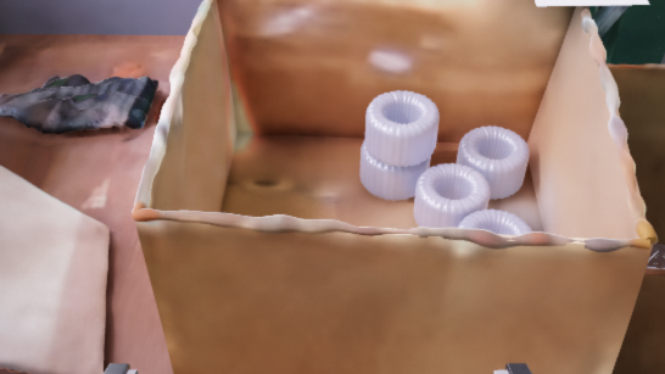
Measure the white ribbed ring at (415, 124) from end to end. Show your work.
Real size ≈ 6.9 cm
Endpoints: (402, 91), (402, 165)
Size in pixels = 165 − 91 = 74 px
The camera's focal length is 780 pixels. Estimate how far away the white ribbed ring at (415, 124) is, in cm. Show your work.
Depth = focal length × real size ÷ size in pixels = 780 × 6.9 ÷ 74 = 72.7 cm
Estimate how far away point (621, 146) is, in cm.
50.7
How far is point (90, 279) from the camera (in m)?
0.645
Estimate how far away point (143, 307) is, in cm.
65.1
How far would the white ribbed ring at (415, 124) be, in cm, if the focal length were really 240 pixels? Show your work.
Depth = focal length × real size ÷ size in pixels = 240 × 6.9 ÷ 74 = 22.4 cm
